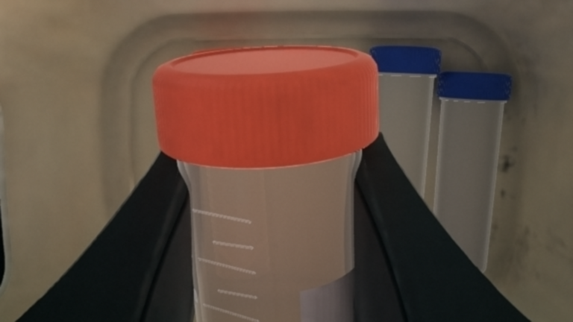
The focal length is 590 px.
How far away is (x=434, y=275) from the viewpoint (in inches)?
2.77

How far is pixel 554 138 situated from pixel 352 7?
114 mm

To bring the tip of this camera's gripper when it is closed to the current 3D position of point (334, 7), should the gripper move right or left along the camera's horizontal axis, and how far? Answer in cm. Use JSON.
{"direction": "right", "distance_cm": 2.6}

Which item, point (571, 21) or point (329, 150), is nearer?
point (329, 150)

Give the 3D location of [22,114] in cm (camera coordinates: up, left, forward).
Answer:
(1.9, 10.7, 23.8)

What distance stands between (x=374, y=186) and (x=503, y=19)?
0.223 m

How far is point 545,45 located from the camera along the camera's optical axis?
266mm

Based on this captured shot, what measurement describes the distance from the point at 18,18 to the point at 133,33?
9.2cm

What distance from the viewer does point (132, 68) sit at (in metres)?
0.311

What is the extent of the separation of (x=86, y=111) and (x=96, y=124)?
0.51 inches

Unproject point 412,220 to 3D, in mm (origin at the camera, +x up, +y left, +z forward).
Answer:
(-8, -17, 79)

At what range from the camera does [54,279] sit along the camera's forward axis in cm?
26.1

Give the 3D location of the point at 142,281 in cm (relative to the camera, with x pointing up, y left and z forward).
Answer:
(-1.5, 1.7, 7.1)

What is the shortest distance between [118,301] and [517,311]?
0.147ft

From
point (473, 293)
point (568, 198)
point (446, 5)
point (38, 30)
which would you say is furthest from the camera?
point (446, 5)

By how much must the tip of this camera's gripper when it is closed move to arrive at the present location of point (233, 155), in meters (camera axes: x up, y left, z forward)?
(0.004, 0.005, -0.028)

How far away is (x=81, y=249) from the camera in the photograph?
0.287 meters

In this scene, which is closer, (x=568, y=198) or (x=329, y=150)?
(x=329, y=150)

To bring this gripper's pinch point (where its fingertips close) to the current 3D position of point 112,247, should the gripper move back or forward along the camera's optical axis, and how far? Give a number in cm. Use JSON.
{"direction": "back", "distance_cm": 3.0}

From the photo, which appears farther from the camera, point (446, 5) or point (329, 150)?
point (446, 5)

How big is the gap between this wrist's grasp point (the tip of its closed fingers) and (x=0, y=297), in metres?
0.163

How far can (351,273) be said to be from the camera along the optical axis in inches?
3.66

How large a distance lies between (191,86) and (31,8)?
0.169 meters

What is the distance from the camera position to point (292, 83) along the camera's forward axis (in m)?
0.076

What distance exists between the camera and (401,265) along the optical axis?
72 millimetres

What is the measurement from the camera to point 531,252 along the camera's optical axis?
29.2 centimetres

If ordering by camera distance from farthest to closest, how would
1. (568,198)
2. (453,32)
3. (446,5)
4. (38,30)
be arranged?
(453,32)
(446,5)
(568,198)
(38,30)
